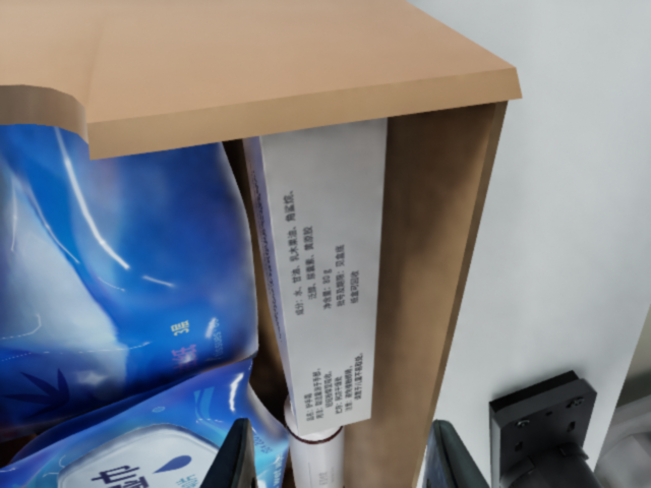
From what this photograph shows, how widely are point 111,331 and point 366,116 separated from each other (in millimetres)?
113

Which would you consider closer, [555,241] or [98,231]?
[98,231]

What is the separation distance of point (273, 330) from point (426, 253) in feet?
0.421

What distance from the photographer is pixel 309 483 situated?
275 mm

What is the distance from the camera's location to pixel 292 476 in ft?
1.012

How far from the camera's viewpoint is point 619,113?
0.665ft

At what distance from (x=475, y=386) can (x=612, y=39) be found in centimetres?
22.0

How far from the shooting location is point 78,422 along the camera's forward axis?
17.4cm

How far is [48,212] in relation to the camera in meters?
0.103

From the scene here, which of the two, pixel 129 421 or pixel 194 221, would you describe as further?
pixel 129 421

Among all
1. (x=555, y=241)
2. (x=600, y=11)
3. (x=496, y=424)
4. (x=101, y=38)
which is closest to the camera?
(x=101, y=38)

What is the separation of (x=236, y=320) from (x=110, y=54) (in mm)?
107

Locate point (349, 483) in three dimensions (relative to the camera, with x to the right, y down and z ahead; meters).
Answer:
(0.014, 0.140, 0.286)

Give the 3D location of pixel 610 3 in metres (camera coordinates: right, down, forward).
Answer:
(0.099, -0.084, 0.170)

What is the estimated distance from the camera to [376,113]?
0.069m

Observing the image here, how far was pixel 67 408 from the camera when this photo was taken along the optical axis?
170 millimetres

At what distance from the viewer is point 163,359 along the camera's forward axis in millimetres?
168
